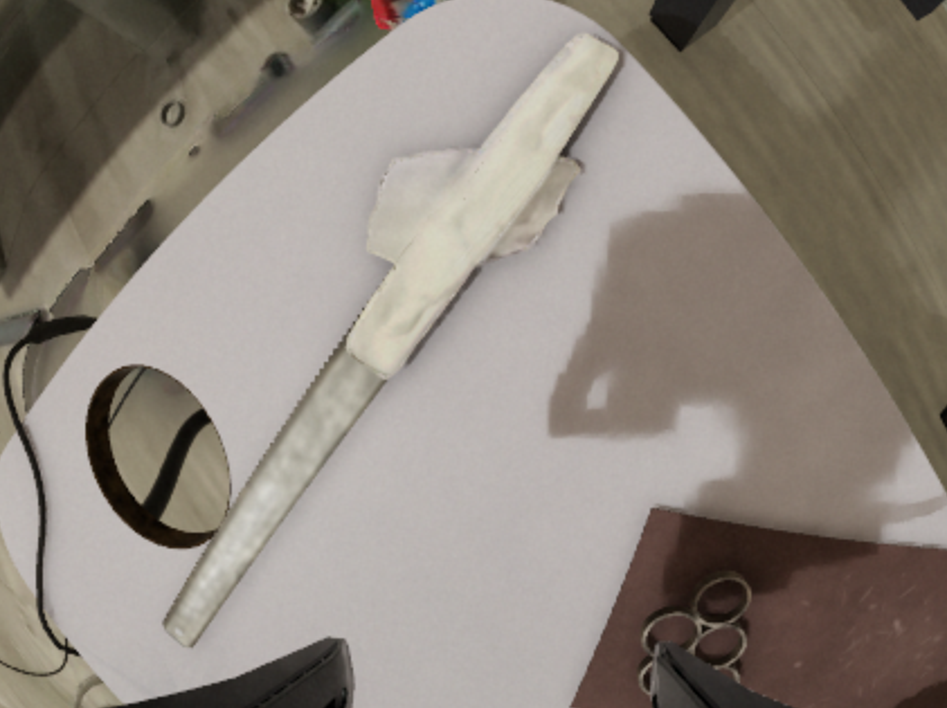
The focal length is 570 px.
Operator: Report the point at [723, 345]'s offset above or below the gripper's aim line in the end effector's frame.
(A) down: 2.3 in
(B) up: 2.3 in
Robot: B
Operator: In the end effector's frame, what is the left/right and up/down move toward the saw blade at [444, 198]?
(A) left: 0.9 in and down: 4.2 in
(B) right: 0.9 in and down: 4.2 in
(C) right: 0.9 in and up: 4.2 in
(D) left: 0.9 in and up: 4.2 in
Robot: D
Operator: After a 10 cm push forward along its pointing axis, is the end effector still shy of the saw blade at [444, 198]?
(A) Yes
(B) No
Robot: B
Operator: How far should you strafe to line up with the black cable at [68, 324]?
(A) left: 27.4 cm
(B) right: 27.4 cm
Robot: A
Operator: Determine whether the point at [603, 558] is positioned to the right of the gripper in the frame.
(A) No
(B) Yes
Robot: B
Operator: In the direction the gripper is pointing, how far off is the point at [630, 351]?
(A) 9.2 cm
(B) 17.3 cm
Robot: A
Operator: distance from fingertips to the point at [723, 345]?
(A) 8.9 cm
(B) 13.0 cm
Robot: B
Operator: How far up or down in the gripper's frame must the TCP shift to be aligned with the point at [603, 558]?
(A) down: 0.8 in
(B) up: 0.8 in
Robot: A
